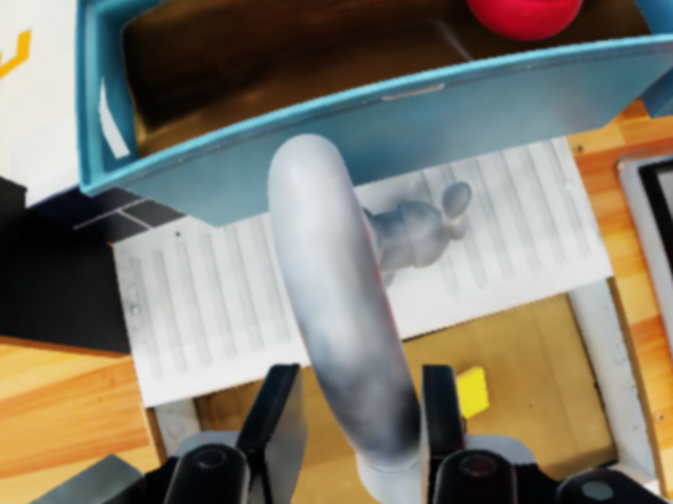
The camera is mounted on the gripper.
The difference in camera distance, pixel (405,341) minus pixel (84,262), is 102 mm.
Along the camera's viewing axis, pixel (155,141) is 199 mm out.
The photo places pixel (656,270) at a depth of 284 mm.
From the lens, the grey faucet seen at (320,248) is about 100 mm away.
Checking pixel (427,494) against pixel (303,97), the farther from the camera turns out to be pixel (303,97).
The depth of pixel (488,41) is 208 mm.
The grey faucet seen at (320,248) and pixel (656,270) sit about 277 mm from each other.
